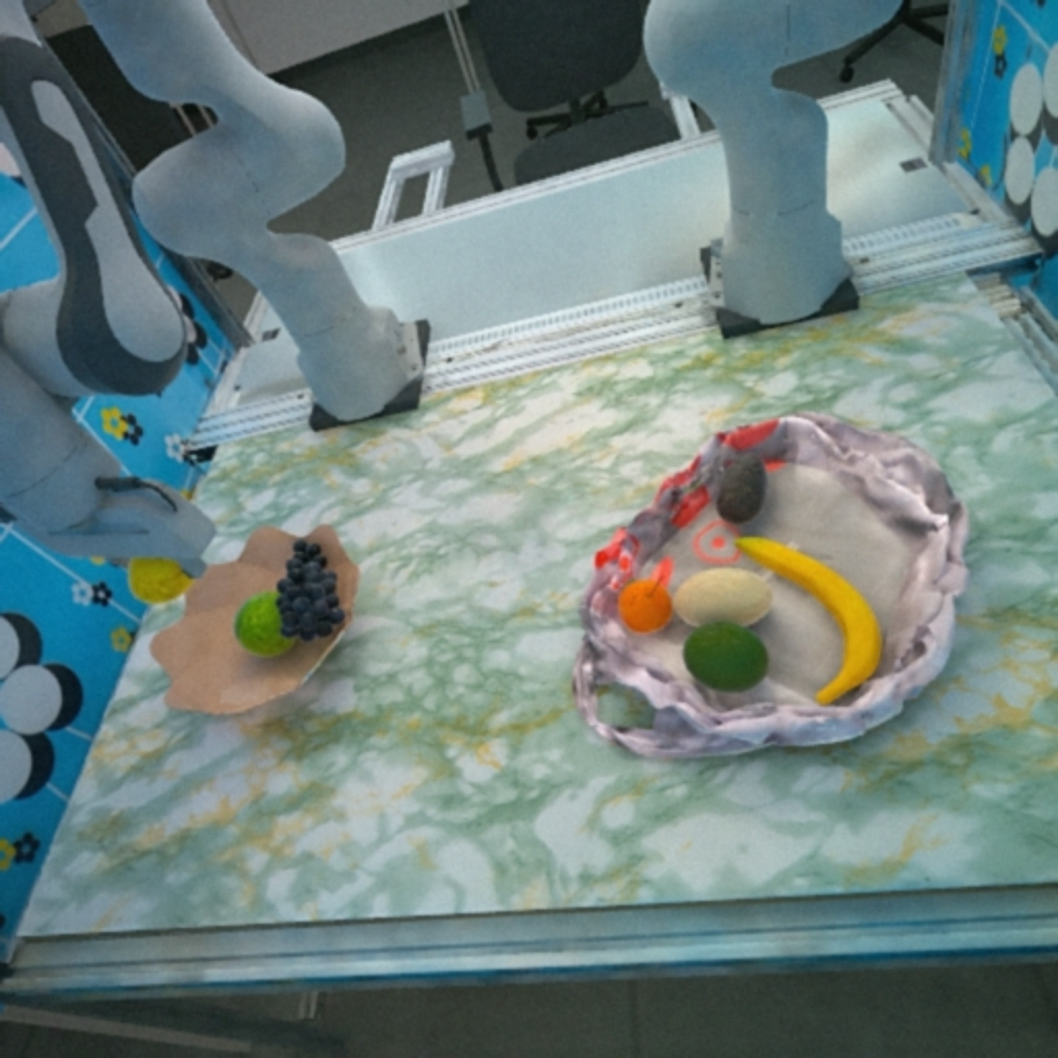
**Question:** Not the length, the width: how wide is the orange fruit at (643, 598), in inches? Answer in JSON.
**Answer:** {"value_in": 2.0}

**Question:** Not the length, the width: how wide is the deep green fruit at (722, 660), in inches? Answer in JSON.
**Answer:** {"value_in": 2.9}

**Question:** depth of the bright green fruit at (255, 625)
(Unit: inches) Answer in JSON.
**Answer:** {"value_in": 30.4}

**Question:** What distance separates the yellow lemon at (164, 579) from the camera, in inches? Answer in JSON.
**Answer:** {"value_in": 26.9}

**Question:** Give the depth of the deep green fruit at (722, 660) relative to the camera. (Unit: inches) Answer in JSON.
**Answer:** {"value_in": 24.0}

